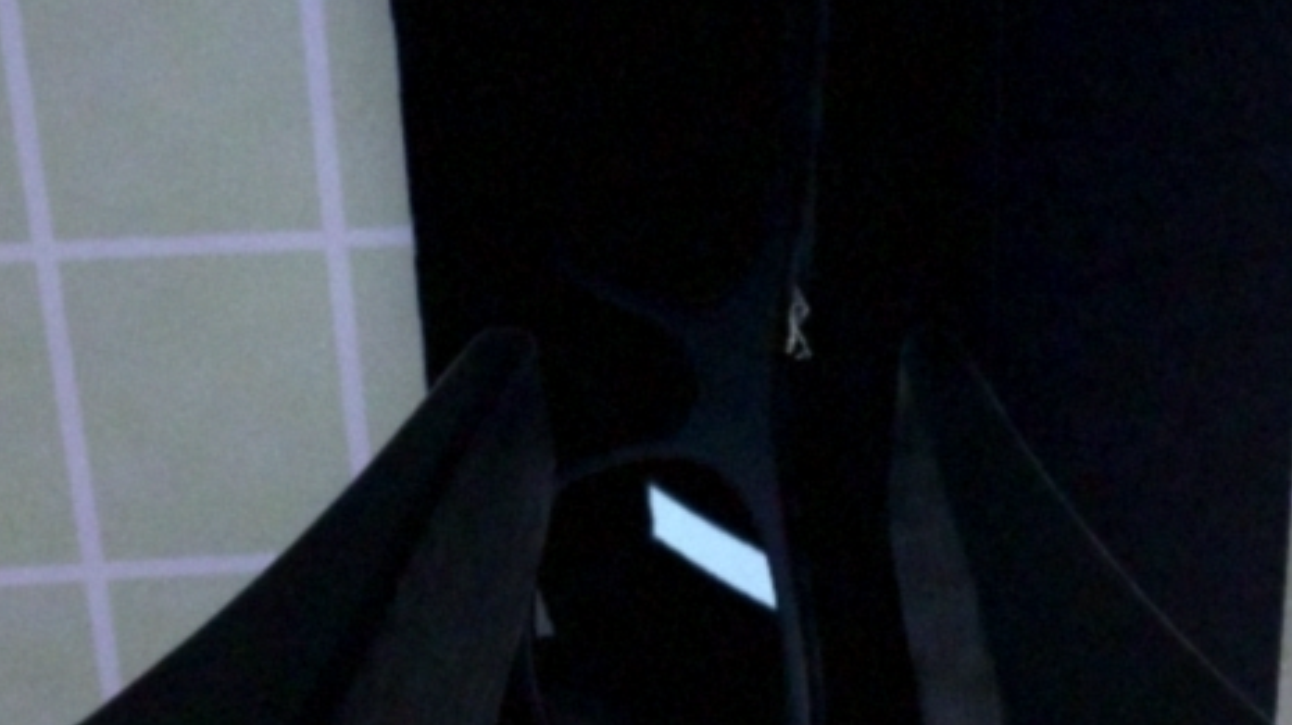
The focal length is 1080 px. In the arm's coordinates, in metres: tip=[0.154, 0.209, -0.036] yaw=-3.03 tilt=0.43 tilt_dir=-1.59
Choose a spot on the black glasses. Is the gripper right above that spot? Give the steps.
Black glasses: at (634, 154)
Spot straight below the gripper: (718, 359)
Offset right in the picture ≈ -0.010 m
Offset up in the picture ≈ 0.023 m
Picture right, in the arm's axes = (cos(yaw), sin(yaw)) = (cos(-3.03), sin(-3.03)) = (-0.994, -0.111)
Picture up, in the arm's axes = (-sin(yaw), cos(yaw)) = (0.111, -0.994)
Move = offset right × picture right + offset up × picture up = -0.010 × (-0.994, -0.111) + 0.023 × (0.111, -0.994) = (0.012, -0.022) m
Target = tip + move = (0.154, 0.209) + (0.012, -0.022) = (0.166, 0.187) m
Length of the move = √(0.012² + (-0.022)²) = 0.025 m
Lined up (within 0.02 m)? 0.025 ≥ 0.02, so no
